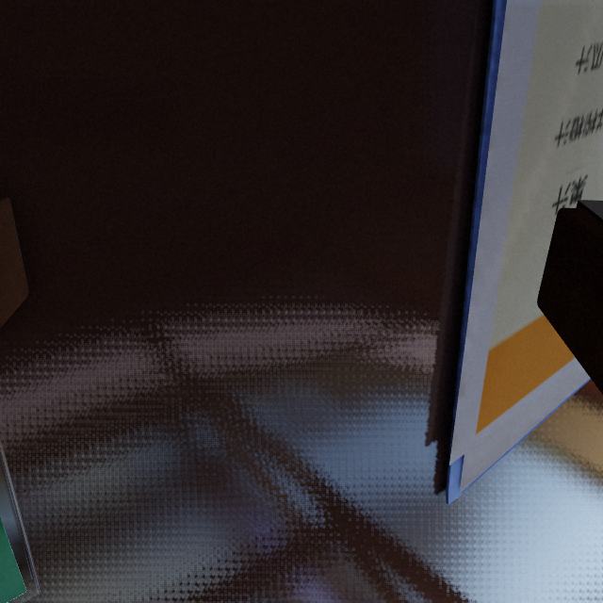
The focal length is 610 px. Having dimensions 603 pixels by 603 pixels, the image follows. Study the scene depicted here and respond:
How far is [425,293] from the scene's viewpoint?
0.169 metres

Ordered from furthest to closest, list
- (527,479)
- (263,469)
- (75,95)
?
(527,479) > (263,469) > (75,95)

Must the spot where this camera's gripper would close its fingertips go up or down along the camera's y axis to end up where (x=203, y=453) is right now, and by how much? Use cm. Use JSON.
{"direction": "down", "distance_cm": 4.1}

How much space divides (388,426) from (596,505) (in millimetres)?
292

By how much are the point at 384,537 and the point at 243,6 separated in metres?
0.176

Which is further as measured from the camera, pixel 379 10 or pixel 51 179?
pixel 379 10

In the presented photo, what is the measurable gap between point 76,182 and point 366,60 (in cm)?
6.3

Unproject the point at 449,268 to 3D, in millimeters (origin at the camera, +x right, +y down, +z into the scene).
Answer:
(42, -9, 173)

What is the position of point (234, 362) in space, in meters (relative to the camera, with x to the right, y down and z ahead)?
(-0.014, 0.013, 0.131)

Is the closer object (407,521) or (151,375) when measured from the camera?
(151,375)

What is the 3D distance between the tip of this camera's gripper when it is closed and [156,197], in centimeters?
3.1

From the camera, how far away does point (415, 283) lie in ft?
0.539

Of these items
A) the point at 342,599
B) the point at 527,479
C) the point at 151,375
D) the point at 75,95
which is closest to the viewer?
the point at 75,95

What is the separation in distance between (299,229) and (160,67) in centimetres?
4.5

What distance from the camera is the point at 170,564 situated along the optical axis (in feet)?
0.467

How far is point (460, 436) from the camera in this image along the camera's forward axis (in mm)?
207

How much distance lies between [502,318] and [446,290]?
30 mm

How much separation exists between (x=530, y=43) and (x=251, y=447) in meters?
0.120

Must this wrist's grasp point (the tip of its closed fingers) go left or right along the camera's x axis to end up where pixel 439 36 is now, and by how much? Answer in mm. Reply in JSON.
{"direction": "right", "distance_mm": 33}

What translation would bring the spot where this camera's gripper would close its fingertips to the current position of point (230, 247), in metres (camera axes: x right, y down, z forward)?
(-0.012, -0.004, 0.033)

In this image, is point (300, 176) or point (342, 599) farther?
point (342, 599)

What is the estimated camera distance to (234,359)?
13.0cm

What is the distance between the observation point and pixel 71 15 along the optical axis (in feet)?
0.276

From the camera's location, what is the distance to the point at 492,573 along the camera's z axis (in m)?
0.308

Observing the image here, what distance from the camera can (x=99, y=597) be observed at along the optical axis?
131 millimetres

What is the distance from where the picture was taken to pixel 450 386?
20.1 centimetres

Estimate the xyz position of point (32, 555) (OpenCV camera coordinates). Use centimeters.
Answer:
(-5.1, 4.8, 11.5)
